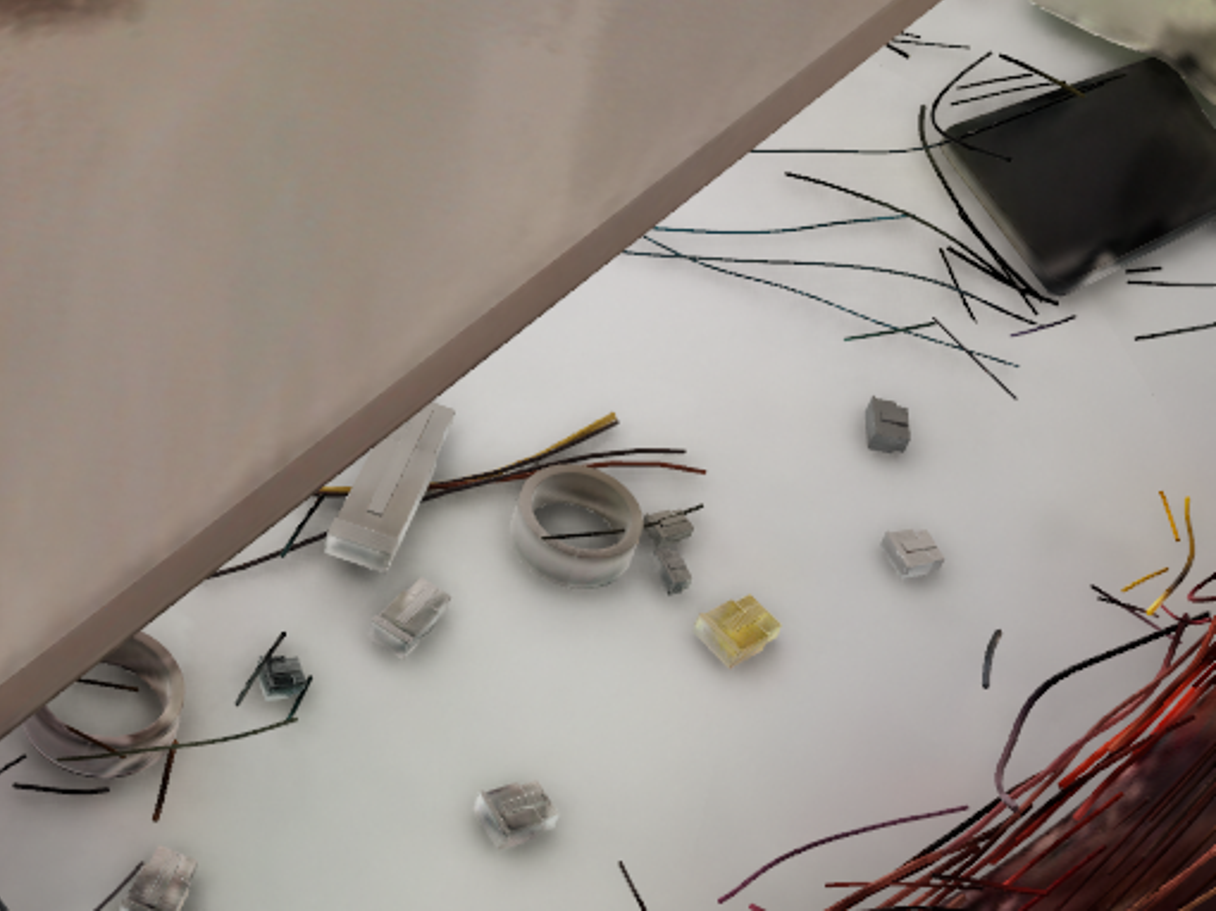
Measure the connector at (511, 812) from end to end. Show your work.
Real size ≈ 2.3 cm
Endpoints: (484, 829), (545, 792)
Apparent size = sqrt((545 - 484)^2 + (829 - 792)^2) = 71 px
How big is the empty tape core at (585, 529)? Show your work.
Real size ≈ 4.4 cm
Endpoints: (515, 506), (636, 546)
Apparent size = sqrt((636 - 515)^2 + (546 - 506)^2) = 127 px
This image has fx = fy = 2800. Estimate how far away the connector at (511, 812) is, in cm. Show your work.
Depth = focal length * real size / apparent size = 2800 * 2.3 / 71 = 90.7 cm
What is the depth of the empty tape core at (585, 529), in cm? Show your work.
Depth = focal length * real size / apparent size = 2800 * 4.4 / 127 = 97.0 cm
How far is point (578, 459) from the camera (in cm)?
101.5
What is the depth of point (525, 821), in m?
0.892
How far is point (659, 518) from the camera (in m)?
1.002
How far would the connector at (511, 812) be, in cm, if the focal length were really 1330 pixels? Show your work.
Depth = focal length * real size / apparent size = 1330 * 2.3 / 71 = 43.1 cm
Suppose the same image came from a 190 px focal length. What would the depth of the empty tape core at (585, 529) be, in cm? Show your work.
Depth = focal length * real size / apparent size = 190 * 4.4 / 127 = 6.6 cm
